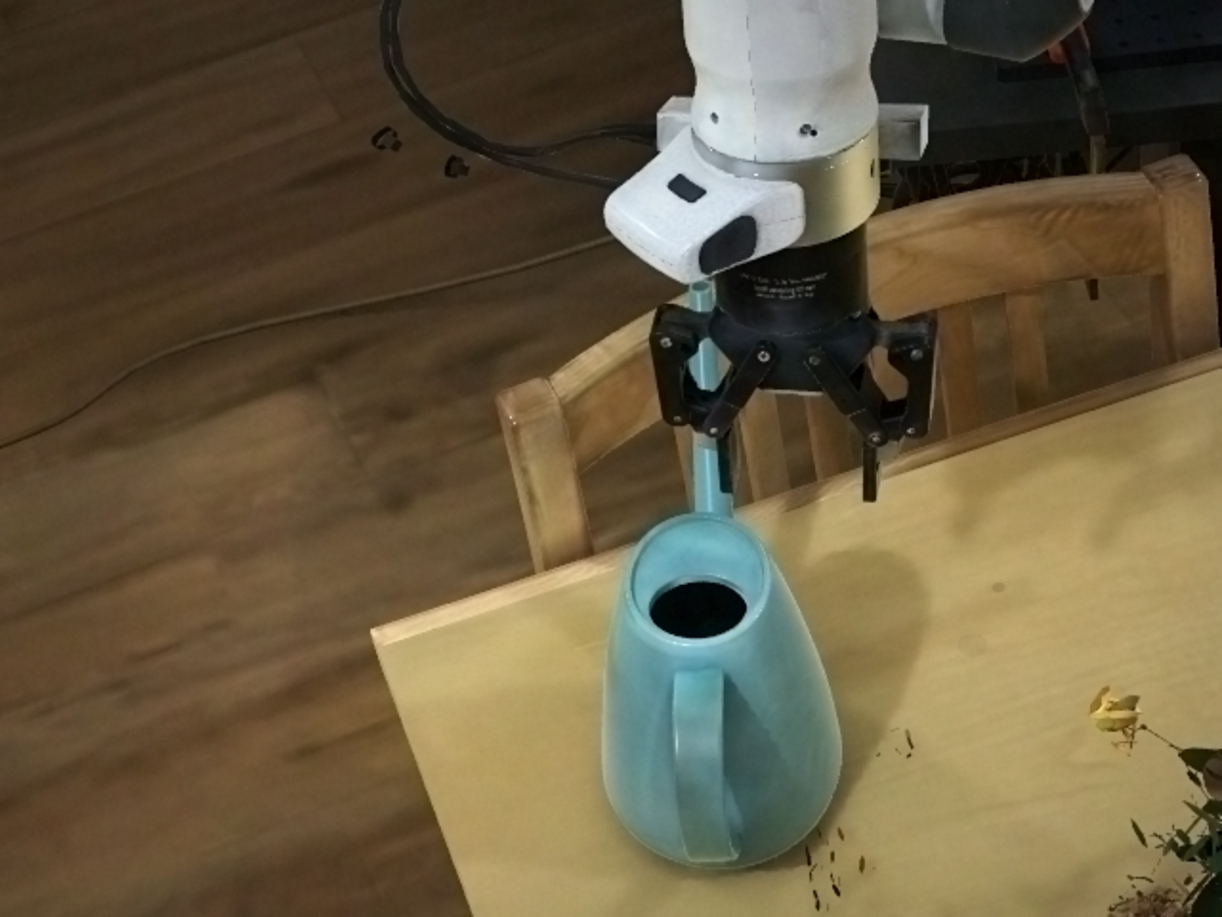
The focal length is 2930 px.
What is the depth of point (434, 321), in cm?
304.7
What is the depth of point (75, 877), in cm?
260.5
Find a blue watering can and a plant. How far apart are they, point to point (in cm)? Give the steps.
Blue watering can: pixel (676, 690), depth ≈ 153.0 cm
Plant: pixel (1213, 851), depth ≈ 138.6 cm
Difference across the image ≈ 25.9 cm
Depth difference = 153.0 - 138.6 = 14.4 cm
Distance = sqrt(difference across the image^2 + depth difference^2) = sqrt(25.9^2 + 14.4^2) = 29.6 cm
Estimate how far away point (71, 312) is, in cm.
312.4
